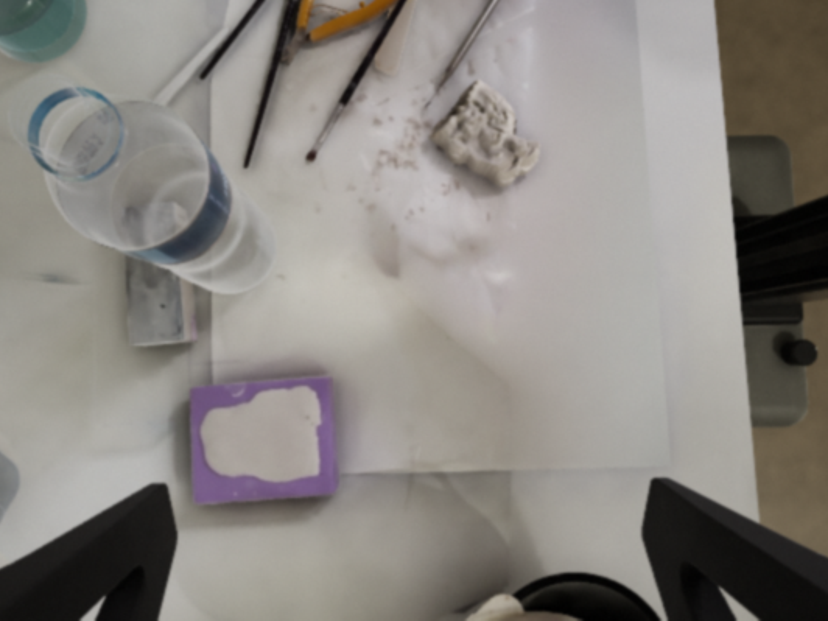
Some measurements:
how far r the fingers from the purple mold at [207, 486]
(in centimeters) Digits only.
29.9

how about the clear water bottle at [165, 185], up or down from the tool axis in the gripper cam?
up

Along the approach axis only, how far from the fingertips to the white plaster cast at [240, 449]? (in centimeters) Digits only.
22.4

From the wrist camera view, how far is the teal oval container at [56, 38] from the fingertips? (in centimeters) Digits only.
43.4

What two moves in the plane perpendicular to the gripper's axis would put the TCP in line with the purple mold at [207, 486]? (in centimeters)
left 11.8, down 17.4

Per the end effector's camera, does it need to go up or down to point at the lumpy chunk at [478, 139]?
up

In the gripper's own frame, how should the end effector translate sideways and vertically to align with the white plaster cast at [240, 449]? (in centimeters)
left 9.7, down 15.3

